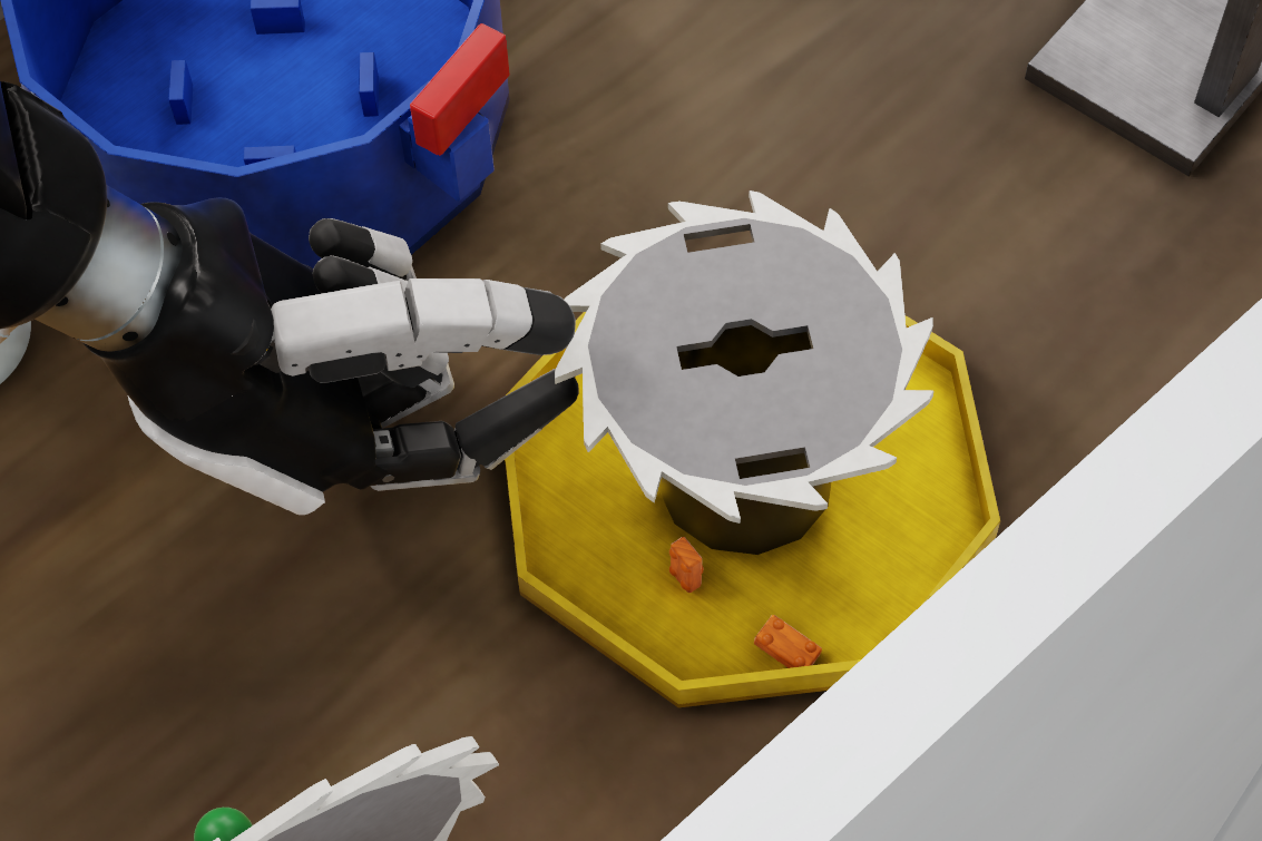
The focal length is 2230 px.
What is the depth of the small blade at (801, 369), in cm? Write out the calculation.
Real size ≈ 12.2 cm
Endpoints: (582, 320), (931, 399)
Size in the image = √((931 - 582)² + (399 - 320)²) = 358 px
Depth = focal length · real size / size in the image = 2230 · 12.2 / 358 = 76.0 cm
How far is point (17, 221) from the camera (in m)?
0.62
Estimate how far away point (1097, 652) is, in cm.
36.1
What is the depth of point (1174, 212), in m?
0.89
